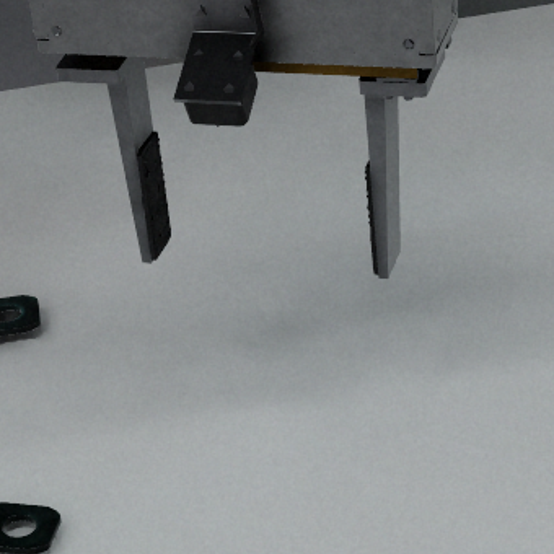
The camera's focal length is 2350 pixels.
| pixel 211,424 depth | 102.0 cm. |
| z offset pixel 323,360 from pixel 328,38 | 14.1 cm. |
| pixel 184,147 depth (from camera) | 123.3 cm. |
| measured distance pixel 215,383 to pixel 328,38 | 19.9 cm. |
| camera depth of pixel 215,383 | 104.6 cm. |
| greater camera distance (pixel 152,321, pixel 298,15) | Pixel 152,321. |
